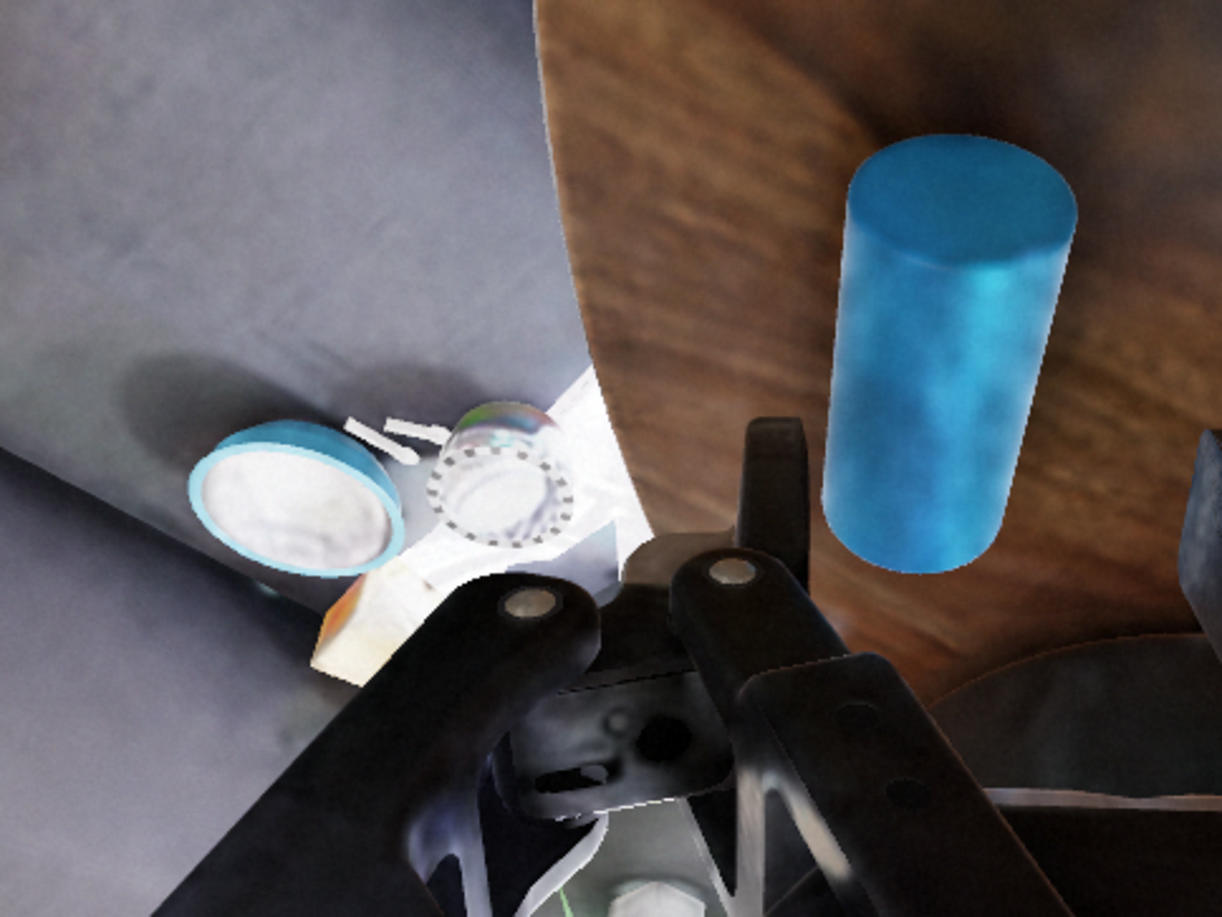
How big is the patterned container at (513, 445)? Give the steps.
Real size ≈ 12.4 cm
Opposite edges: (432, 474), (573, 474)
Apparent size = 573 - 432 = 141 px
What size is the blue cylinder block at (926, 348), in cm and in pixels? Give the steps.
Real size ≈ 6.4 cm
Opposite edges: (873, 562), (979, 136)
Apparent size = √((979 - 873)² + (562 - 136)²) = 439 px
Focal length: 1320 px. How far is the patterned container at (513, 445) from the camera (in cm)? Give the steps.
Distance from the camera = focal length · real size / apparent size = 1320 · 12.4 / 141 = 116.1 cm
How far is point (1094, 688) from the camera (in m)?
0.242
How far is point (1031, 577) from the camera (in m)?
0.252
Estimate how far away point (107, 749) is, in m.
1.228
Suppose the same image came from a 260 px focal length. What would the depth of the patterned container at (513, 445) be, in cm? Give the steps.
Distance from the camera = focal length · real size / apparent size = 260 · 12.4 / 141 = 22.9 cm
